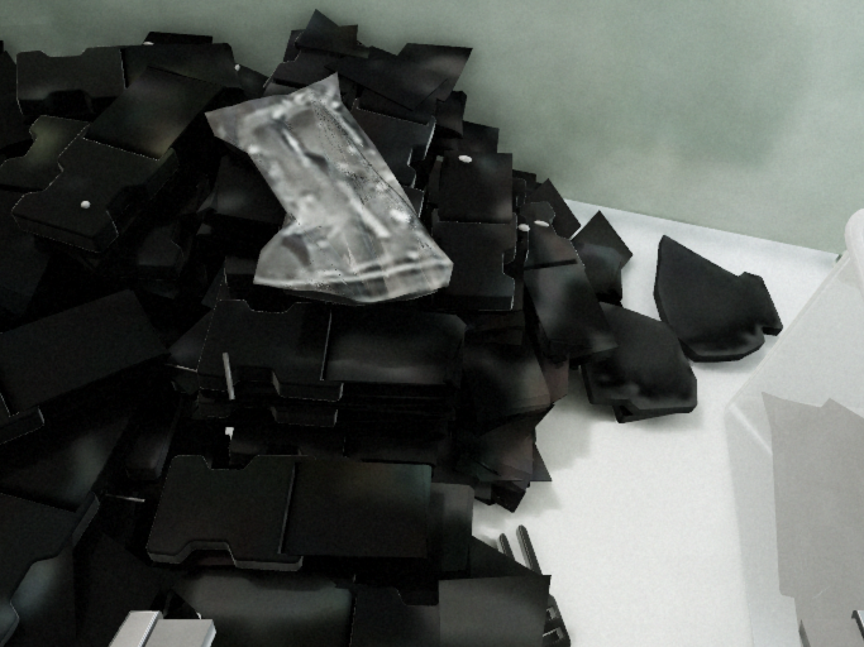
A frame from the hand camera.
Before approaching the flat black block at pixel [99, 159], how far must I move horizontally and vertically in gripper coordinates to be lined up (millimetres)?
Left: 204mm, down: 27mm.

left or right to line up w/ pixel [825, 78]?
Right.

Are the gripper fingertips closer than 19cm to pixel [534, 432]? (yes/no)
No.

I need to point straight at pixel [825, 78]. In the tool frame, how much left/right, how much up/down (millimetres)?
Right: 178mm, down: 26mm.

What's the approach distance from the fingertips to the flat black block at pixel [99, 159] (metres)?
Approximately 0.249m.

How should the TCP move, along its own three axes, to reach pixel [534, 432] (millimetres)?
Left: 1mm, down: 180mm, forward: 236mm.

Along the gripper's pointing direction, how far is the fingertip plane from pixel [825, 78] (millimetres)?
Approximately 381mm.

